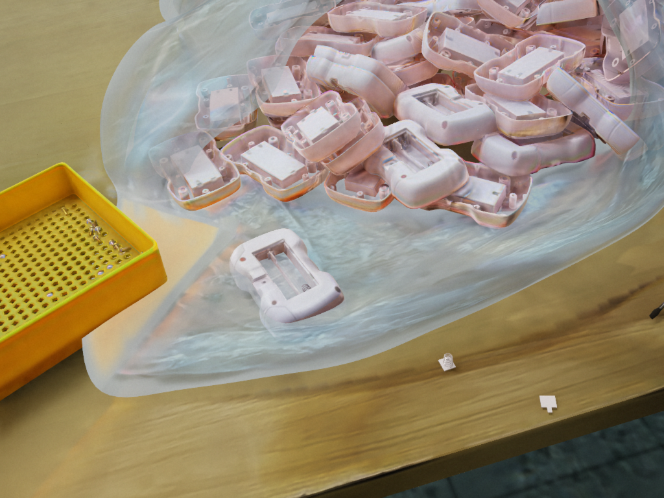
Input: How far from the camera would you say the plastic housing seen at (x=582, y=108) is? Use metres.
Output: 0.494 m
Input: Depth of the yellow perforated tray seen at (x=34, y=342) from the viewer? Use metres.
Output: 0.406 m
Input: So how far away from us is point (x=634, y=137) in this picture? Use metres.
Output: 0.474 m
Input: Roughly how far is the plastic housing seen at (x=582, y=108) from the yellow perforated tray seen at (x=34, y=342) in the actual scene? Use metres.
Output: 0.410 m
